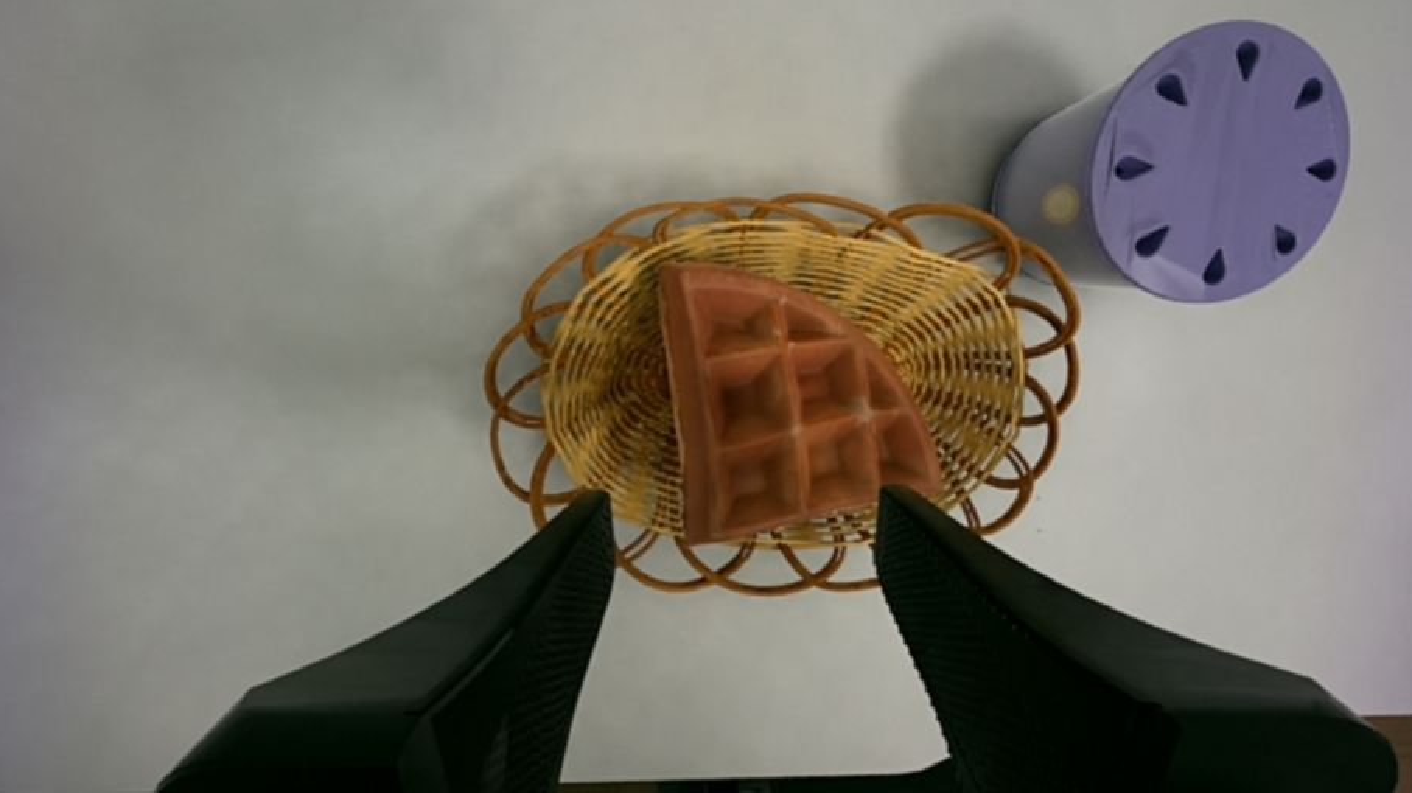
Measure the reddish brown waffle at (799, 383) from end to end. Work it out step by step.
Physical span: about 6.8 cm
Edges: (790, 284), (813, 517)
Apparent span = sqrt((813 - 790)^2 + (517 - 284)^2) = 234 px
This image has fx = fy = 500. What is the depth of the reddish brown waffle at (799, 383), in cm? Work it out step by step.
Depth = focal length * physical span / apparent span = 500 * 6.8 / 234 = 14.5 cm
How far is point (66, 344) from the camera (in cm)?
17.5
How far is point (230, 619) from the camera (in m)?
0.20
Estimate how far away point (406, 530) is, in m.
0.20
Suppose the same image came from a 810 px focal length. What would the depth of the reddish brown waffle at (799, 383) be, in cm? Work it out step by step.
Depth = focal length * physical span / apparent span = 810 * 6.8 / 234 = 23.5 cm
